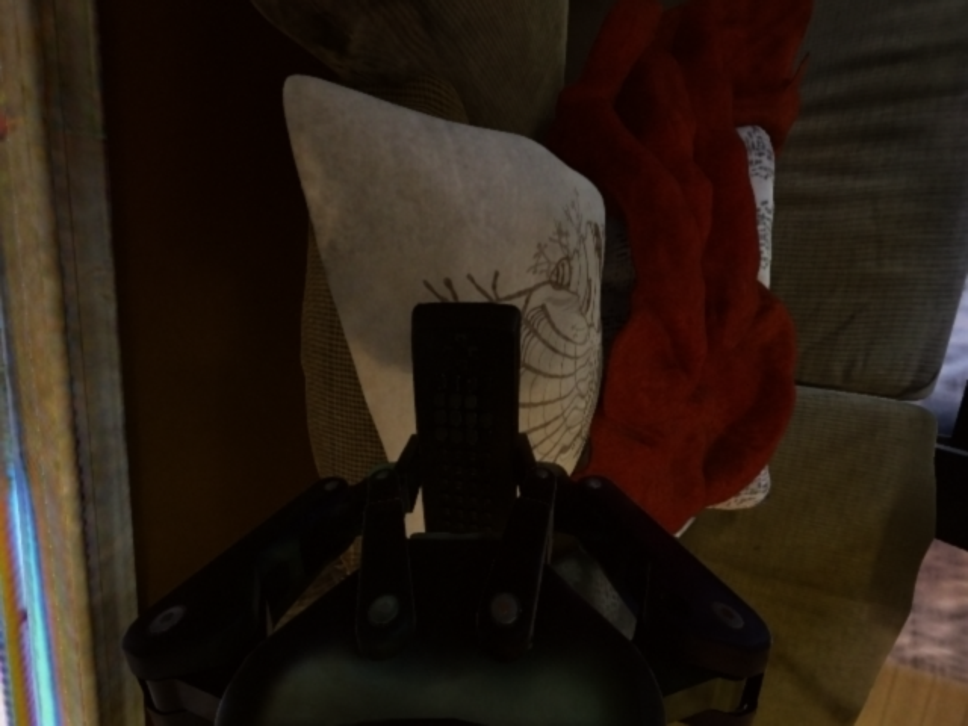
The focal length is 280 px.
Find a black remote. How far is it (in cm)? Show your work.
Location: (454, 412)
Edge pixels: (416, 417), (518, 417)
Apparent span = 518 - 416 = 102 px
Physical span ~ 5.2 cm
Distance = focal length * physical span / apparent span = 280 * 5.2 / 102 = 14.3 cm
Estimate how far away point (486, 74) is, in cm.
31.1
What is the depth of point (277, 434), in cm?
57.3
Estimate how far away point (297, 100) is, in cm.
15.3
